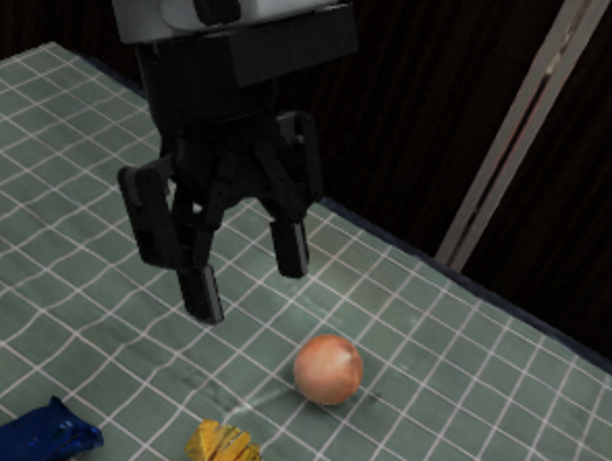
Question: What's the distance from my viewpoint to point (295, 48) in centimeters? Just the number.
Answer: 42.1

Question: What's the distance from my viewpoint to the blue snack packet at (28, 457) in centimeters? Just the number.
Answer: 59.7

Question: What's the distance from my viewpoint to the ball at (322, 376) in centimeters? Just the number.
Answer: 71.3

